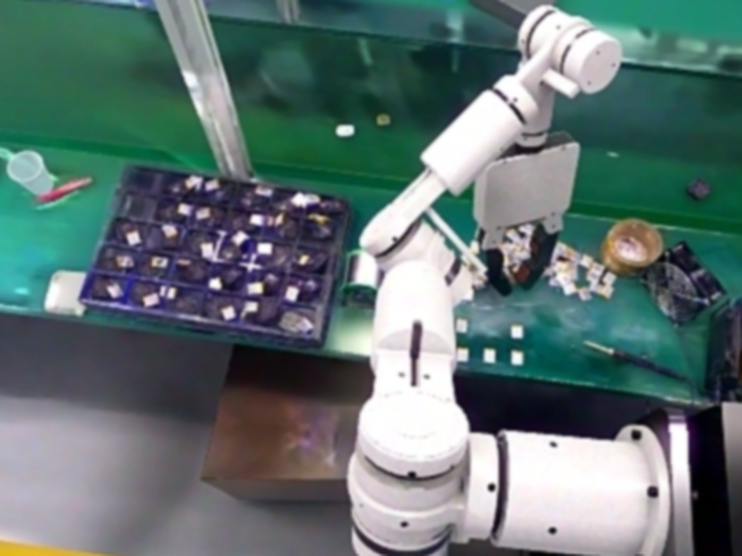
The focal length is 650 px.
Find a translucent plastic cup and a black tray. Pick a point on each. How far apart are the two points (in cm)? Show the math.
Translucent plastic cup: at (18, 167), depth: about 124.8 cm
Black tray: at (138, 181), depth: about 124.8 cm
Offset in the image plane: about 23.3 cm
Depth offset = 124.8 - 124.8 = 0.0 cm
Distance = sqrt(offset in the image plane^2 + depth offset^2) = sqrt(23.3^2 + 0.0^2) = 23.3 cm
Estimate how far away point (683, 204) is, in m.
1.285
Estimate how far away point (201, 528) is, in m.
1.800
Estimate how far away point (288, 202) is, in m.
1.224
